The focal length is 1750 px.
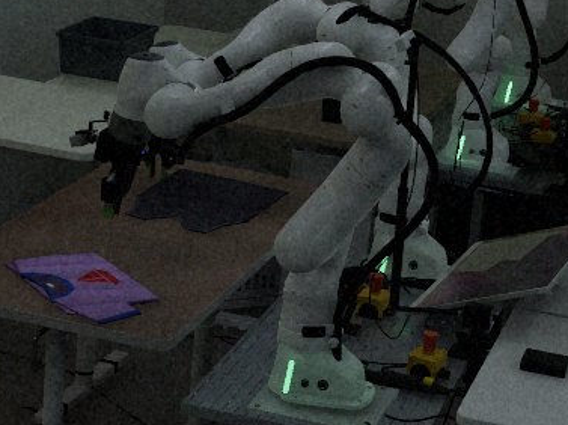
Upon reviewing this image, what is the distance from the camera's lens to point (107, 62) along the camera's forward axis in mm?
5914

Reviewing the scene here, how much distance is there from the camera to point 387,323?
4138 millimetres

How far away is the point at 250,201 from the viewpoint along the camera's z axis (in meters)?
4.448

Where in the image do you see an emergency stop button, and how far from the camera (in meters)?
(427, 357), 3.818 meters

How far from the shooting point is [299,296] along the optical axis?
3.579 m

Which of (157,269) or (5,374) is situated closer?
(157,269)

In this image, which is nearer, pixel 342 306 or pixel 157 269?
pixel 342 306

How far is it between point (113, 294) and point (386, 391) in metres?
0.617

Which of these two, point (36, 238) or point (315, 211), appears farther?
point (36, 238)

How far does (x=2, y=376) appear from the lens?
5394 millimetres

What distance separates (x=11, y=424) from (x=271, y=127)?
1.259 meters

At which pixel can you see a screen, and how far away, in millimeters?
(553,252), 4235 millimeters

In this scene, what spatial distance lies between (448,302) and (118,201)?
851 mm

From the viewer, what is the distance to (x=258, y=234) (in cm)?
422.4

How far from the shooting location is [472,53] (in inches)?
209.54

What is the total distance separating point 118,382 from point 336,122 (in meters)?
1.091

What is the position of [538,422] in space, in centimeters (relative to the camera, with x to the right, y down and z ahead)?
(51.9, 42.8, 356.8)

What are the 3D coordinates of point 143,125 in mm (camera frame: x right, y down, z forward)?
(-283, -175, 3535)

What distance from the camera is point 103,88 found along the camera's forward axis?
5.852 m
